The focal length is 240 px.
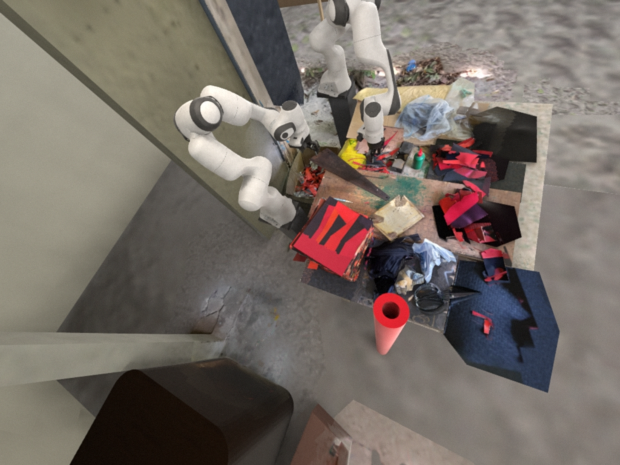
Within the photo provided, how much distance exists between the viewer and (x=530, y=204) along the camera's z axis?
1081mm

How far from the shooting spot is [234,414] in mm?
1153

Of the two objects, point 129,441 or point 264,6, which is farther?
point 264,6

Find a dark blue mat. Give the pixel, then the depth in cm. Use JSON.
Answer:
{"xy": [524, 362], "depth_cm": 87.1}

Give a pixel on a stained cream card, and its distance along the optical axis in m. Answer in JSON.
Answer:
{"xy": [401, 214], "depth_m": 1.168}

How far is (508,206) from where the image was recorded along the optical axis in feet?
3.41

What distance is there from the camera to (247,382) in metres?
1.60

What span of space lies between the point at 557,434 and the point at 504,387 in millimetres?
292

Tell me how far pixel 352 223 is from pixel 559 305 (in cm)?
163.9

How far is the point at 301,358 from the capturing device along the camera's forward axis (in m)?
1.81

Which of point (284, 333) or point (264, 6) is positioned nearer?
point (264, 6)

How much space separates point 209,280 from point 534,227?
2.41 m

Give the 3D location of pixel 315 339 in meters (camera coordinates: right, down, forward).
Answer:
(0.040, 0.839, 1.836)

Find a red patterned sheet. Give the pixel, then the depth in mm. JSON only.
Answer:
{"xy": [344, 239], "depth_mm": 962}

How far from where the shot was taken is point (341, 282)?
3.802 feet

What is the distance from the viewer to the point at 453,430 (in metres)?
1.43

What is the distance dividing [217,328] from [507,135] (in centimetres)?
242.1

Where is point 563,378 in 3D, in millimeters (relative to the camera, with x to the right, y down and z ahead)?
(1509, 865, 1398)

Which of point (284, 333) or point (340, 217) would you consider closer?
point (340, 217)

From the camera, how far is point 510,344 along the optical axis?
2.957 feet
